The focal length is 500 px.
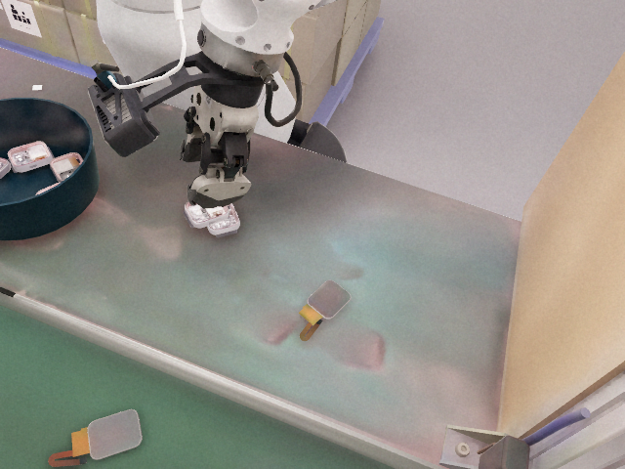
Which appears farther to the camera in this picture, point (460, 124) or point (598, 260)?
point (460, 124)

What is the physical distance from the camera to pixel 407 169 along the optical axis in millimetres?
1884

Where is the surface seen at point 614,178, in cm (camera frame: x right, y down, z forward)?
(25.0, -4.6, 41.5)

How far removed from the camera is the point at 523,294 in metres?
0.545

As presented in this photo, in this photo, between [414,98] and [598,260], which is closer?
[598,260]

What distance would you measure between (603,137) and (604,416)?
0.904ft

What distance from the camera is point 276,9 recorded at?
0.376 meters

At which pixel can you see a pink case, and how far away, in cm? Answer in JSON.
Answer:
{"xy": [20, 161], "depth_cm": 62.3}

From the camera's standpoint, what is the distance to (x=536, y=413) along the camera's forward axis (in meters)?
0.405

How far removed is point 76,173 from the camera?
54.2 centimetres

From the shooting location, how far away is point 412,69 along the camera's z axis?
230.7cm

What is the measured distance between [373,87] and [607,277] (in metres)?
1.944

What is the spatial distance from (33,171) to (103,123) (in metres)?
0.280

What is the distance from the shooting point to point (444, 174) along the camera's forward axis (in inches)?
74.34

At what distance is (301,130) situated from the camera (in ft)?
4.959

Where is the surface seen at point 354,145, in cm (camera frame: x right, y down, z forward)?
(16.0, -34.5, 193.9)

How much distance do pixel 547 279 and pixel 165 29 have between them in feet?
1.908

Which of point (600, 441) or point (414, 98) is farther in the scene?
point (414, 98)
